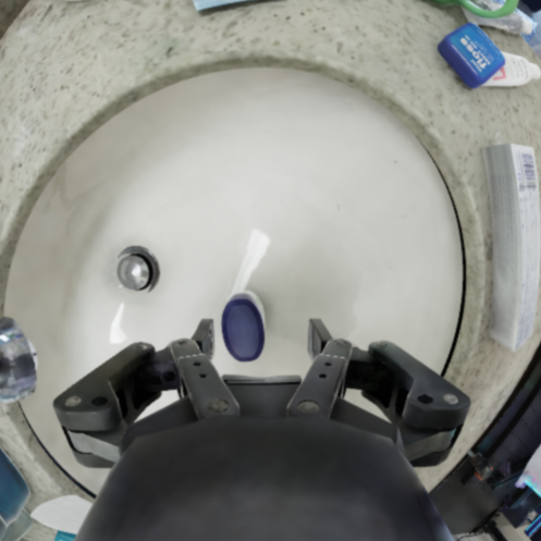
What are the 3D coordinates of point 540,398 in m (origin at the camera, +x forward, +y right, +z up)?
(0.277, 0.441, -0.198)

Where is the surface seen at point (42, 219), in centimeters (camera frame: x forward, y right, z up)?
(17.0, -17.7, 4.3)

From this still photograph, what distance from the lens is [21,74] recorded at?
0.10m

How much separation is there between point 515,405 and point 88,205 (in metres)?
0.60

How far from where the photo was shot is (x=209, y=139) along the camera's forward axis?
227 mm

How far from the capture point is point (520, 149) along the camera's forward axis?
0.12 m

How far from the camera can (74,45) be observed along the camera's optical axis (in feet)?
0.34

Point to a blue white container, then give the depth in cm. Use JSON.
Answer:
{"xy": [248, 324], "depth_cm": 22.7}

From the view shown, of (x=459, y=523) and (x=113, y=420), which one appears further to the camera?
(x=459, y=523)

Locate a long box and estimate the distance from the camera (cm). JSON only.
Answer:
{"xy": [514, 240], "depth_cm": 14.0}

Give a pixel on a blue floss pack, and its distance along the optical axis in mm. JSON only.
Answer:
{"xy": [472, 59], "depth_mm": 118}

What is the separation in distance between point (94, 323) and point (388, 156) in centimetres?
32.6

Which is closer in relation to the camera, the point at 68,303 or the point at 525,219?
the point at 525,219

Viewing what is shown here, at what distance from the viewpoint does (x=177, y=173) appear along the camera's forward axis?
0.811 feet

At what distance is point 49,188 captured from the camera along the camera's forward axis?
15.5 centimetres

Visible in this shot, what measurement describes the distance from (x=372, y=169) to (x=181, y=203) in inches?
7.00

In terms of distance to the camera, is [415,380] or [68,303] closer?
[415,380]

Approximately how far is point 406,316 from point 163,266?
0.814 feet

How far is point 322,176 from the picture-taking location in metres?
0.24

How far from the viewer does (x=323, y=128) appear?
0.20m
